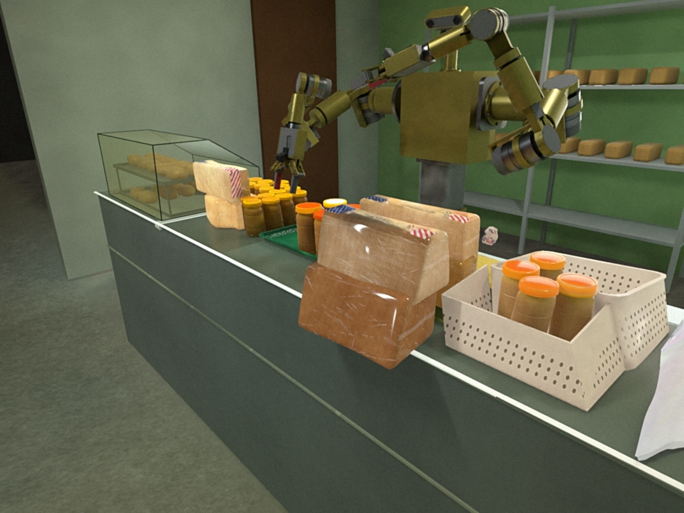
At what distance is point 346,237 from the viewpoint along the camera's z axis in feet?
3.126

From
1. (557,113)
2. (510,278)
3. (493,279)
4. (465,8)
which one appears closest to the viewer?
(510,278)

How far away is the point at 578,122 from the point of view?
133.8cm

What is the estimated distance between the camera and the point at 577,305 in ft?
2.578

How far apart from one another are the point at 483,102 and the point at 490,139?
0.185 metres

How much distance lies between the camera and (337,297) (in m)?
0.926

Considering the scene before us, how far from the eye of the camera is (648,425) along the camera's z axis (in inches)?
25.50

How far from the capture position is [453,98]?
59.58 inches

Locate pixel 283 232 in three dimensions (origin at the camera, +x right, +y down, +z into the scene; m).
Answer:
(-0.192, -0.080, 1.515)

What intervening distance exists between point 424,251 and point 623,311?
0.357 metres

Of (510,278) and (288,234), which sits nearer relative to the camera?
(510,278)

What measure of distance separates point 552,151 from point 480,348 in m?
0.531

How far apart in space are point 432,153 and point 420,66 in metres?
0.514

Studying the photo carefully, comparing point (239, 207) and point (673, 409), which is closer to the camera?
point (673, 409)

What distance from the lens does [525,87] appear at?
1.040m

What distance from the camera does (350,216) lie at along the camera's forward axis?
3.191 ft

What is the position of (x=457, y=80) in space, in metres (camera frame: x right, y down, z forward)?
(0.370, -0.566, 1.487)
